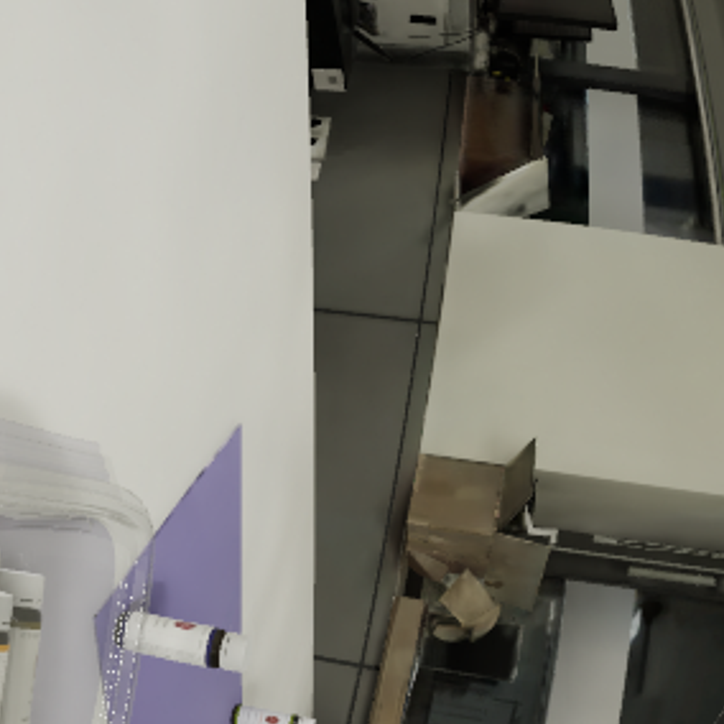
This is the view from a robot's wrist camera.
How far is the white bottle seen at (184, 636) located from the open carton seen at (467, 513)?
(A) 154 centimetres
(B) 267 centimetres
(A) 154 centimetres

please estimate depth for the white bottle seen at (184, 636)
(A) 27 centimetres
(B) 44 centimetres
(B) 44 centimetres

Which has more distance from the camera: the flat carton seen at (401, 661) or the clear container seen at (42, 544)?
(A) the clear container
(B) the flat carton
(B) the flat carton

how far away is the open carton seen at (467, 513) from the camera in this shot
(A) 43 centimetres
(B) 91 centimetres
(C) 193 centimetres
(C) 193 centimetres

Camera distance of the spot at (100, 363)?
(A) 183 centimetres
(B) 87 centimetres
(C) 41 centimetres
(C) 41 centimetres

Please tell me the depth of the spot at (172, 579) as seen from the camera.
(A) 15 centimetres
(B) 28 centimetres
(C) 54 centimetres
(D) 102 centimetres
(C) 54 centimetres

